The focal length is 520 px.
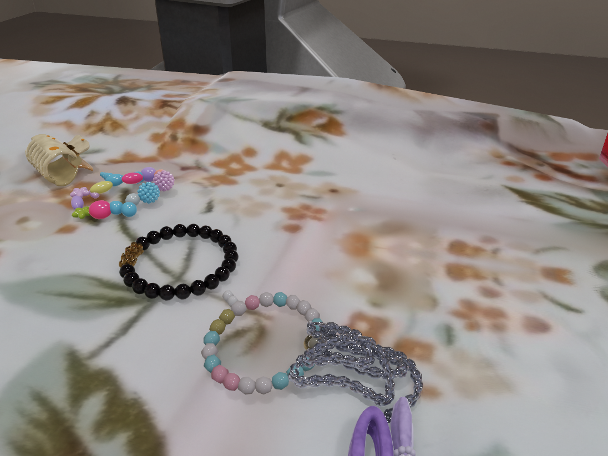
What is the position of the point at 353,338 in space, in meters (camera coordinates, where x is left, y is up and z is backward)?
(-0.022, -0.049, -0.232)

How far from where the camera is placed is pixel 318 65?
875mm

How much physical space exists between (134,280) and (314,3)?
2.826ft

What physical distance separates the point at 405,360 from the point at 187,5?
2.127 ft

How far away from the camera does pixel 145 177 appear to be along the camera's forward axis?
0.360 m

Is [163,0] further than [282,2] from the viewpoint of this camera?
No

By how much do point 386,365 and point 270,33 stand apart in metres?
0.791

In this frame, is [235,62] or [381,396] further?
[235,62]

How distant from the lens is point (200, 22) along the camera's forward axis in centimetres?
72.7

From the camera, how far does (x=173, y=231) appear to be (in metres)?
0.307

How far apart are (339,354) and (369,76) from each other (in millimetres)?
786

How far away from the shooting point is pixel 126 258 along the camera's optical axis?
280mm

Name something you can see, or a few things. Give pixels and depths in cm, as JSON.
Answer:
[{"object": "black bead bracelet", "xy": [127, 274], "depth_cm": 27.0}, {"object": "pastel bead bracelet", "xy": [278, 384], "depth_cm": 21.7}, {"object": "colourful chunky bead bracelet", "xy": [102, 206], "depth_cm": 32.1}, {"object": "silver chain necklace", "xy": [350, 361], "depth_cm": 22.0}]

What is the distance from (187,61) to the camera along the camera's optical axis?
77.0cm

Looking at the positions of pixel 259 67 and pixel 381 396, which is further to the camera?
pixel 259 67

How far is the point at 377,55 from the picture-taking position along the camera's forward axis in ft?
3.297

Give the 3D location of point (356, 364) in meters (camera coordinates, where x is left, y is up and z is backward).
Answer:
(-0.022, -0.057, -0.220)

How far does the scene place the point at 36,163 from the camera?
0.356 m
